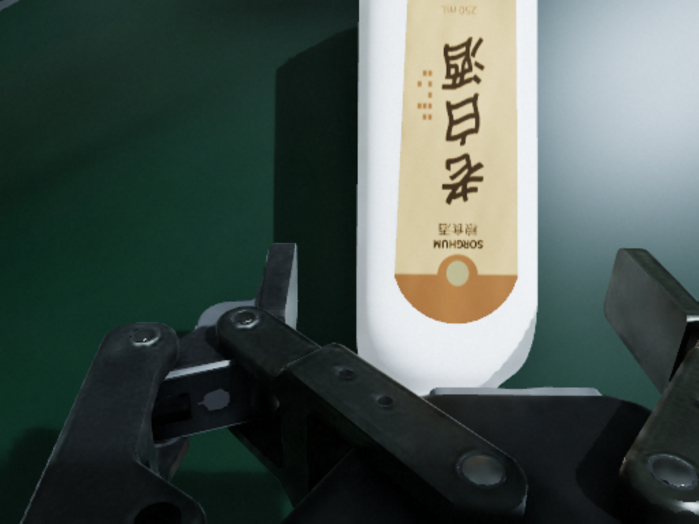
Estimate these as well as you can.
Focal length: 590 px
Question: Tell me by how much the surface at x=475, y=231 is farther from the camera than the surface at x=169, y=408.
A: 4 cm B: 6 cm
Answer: B: 6 cm

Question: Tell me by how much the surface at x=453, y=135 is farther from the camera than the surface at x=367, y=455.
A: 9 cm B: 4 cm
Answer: A: 9 cm

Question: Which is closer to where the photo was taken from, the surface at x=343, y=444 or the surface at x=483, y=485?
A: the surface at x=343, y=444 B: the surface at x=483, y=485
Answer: B: the surface at x=483, y=485

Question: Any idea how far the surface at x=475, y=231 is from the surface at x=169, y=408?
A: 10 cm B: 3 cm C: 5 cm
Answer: A: 10 cm

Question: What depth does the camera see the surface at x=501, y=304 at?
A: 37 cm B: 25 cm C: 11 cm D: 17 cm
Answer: D: 17 cm

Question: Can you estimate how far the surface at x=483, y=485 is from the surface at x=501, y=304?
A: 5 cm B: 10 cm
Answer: B: 10 cm

